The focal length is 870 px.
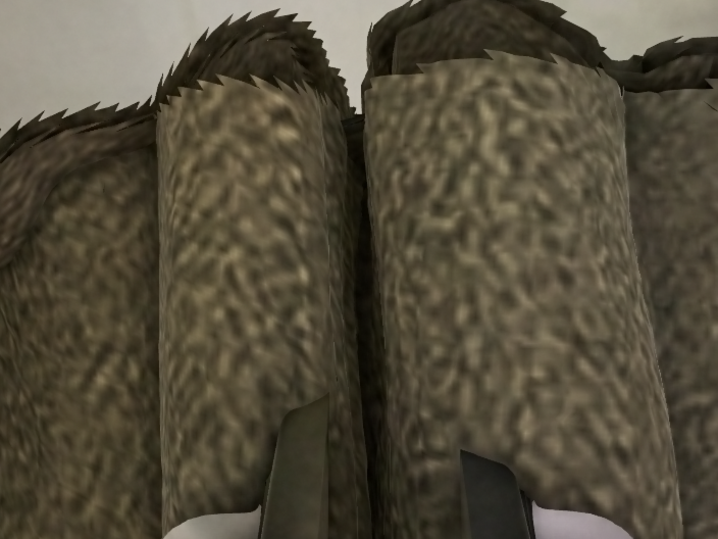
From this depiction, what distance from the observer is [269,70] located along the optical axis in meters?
0.16

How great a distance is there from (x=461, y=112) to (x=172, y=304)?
49 millimetres

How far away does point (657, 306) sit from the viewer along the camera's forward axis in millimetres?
132

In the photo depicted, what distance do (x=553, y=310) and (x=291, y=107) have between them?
4.9cm

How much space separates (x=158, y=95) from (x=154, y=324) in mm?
38

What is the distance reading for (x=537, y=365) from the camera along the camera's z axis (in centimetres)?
10.8

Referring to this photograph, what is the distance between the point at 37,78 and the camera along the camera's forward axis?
68.7cm

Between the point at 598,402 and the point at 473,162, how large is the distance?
3.5 centimetres

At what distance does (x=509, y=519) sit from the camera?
9.7cm

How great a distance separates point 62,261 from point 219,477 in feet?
0.18

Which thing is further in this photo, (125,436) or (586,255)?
(125,436)

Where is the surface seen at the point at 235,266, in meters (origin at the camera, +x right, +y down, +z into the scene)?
(-0.017, 0.000, 0.120)

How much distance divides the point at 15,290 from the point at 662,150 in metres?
0.11

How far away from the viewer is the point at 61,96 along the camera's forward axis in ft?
2.31

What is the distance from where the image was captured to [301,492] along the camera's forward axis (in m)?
0.10

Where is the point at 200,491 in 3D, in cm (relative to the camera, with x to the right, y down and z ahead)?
(-2.1, 3.0, 11.8)

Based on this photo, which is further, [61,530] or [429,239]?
[61,530]

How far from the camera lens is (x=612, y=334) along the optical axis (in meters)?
0.11

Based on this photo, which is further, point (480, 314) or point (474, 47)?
point (474, 47)

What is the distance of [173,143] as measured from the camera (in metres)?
0.13

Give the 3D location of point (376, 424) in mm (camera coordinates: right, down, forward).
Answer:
(3, 25, 140)
